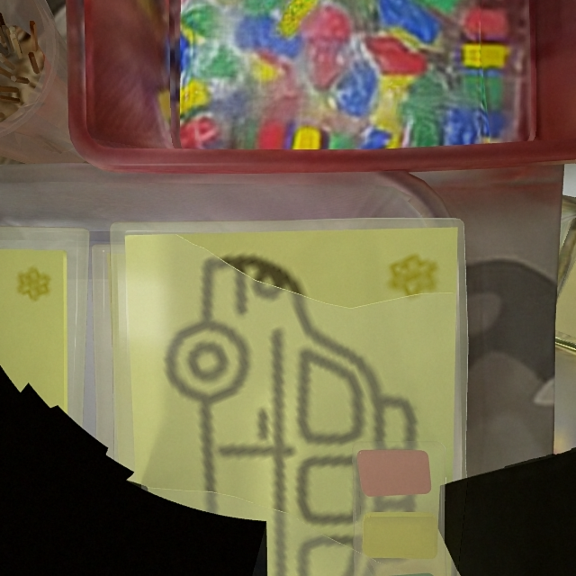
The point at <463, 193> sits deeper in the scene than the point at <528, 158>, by 5 cm.
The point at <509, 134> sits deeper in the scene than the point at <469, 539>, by 9 cm.
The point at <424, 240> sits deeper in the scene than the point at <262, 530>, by 8 cm.
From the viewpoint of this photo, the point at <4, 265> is 14 cm away.
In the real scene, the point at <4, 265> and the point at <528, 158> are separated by 18 cm, point to point.
